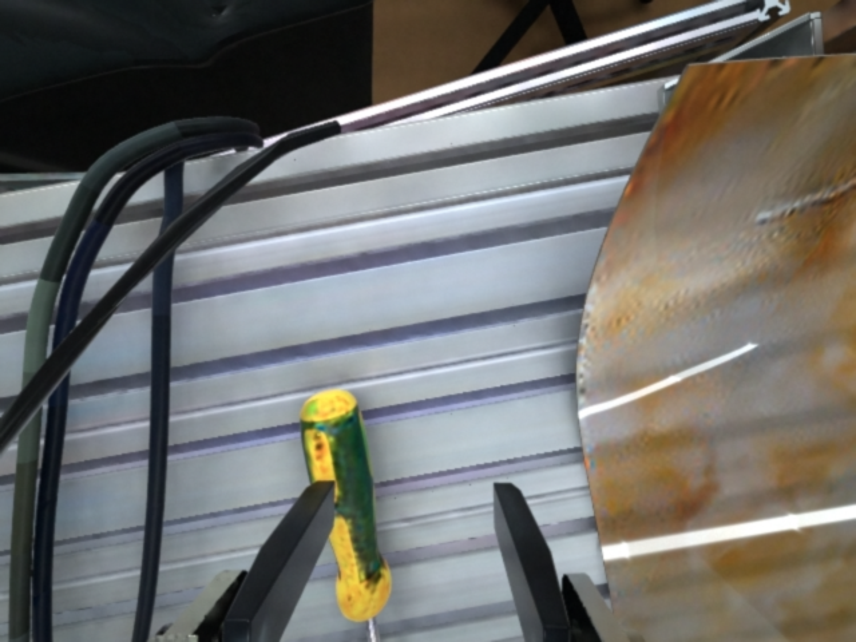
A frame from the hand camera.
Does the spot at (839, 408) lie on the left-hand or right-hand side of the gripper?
Right.
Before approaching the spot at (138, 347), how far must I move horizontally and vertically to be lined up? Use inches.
5.5 inches to the left; 2.3 inches up.
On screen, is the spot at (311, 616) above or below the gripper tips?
Below.
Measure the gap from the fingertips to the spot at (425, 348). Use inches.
About 2.7 inches.
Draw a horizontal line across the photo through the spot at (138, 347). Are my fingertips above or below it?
Below.
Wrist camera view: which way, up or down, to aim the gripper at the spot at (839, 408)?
Up.
